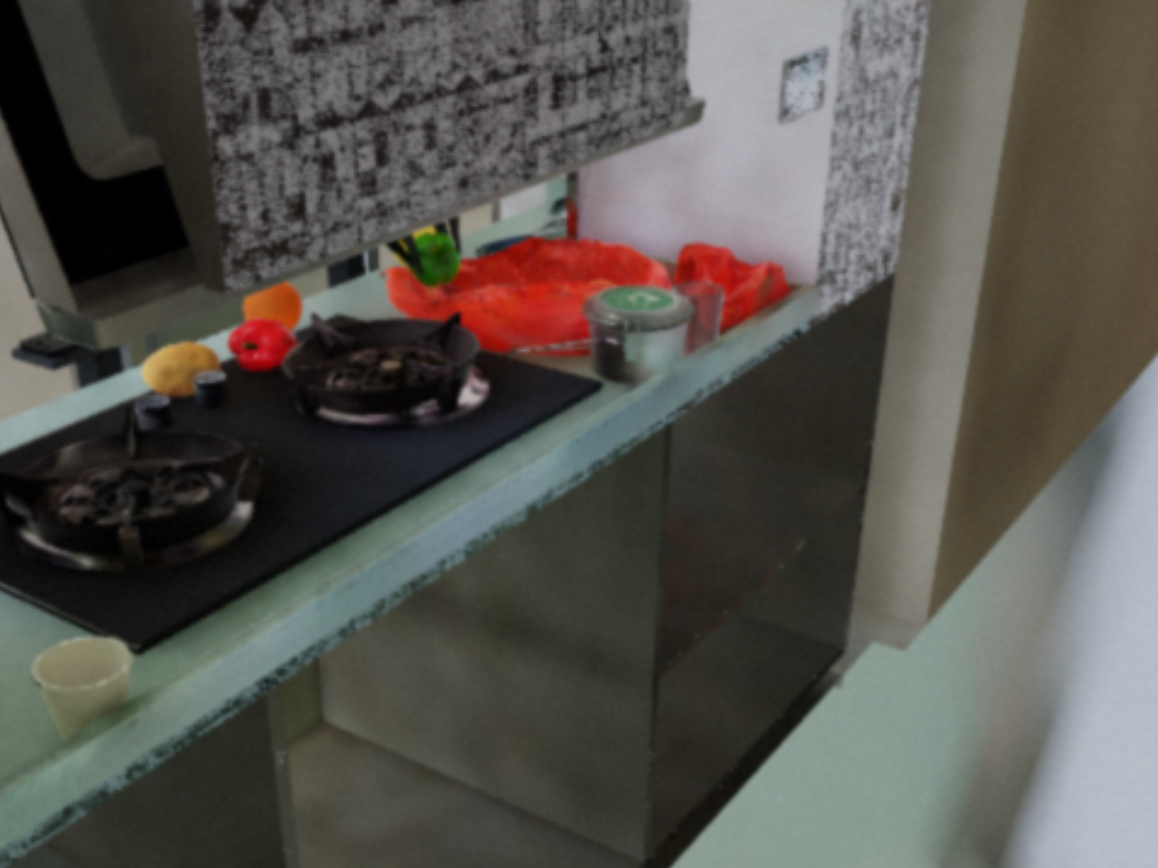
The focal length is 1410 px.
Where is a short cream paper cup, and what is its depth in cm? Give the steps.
Position in the image: (83, 675)
Endpoints: (46, 698), (133, 655)
Apparent size = sqrt((133 - 46)^2 + (698 - 655)^2) = 97 px
Physical size: about 7.3 cm
Distance from the camera = focal length * physical size / apparent size = 1410 * 7.3 / 97 = 106.1 cm
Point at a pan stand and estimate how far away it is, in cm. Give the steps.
Position in the image: (374, 401)
Endpoints: (281, 362), (471, 362)
Apparent size = 471 - 281 = 190 px
Physical size: about 23.9 cm
Distance from the camera = focal length * physical size / apparent size = 1410 * 23.9 / 190 = 177.4 cm
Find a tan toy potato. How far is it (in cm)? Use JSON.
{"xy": [182, 360], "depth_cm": 169.1}
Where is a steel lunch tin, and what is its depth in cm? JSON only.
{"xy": [640, 326], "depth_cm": 170.6}
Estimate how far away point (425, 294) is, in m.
1.967
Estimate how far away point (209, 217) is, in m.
1.027
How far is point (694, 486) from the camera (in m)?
2.381
